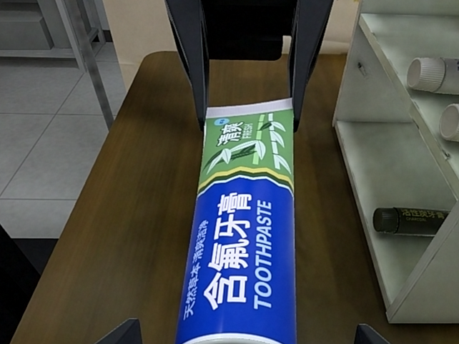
How far laterally do the gripper fingers have to travel to be aligned with the spot at pixel 103,243 in cm?
Left: 16.8 cm.
How far laterally do the gripper fingers have to travel to be aligned with the spot at pixel 108,180 in cm?
Left: 19.2 cm.
Report the distance the spot at pixel 108,180 lies ahead of the fingertips along the gripper's heading. Report lengths in cm.
34.2 cm.
Is the spot at pixel 103,243 beyond where the jaws end up after a 44 cm advance along their pointing direction?
No.
